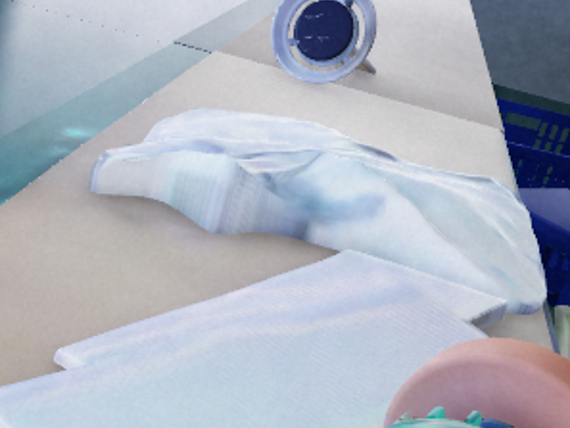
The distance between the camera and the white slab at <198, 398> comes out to 44.0 cm.
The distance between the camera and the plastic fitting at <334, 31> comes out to 123.0 cm.
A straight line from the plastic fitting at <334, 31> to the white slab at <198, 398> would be 85.1 cm long.
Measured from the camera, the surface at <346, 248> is 71.6 cm away.
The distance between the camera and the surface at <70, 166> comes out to 73.9 cm.
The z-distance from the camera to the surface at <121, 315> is 53.3 cm.
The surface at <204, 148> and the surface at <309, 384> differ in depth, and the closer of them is the surface at <309, 384>.
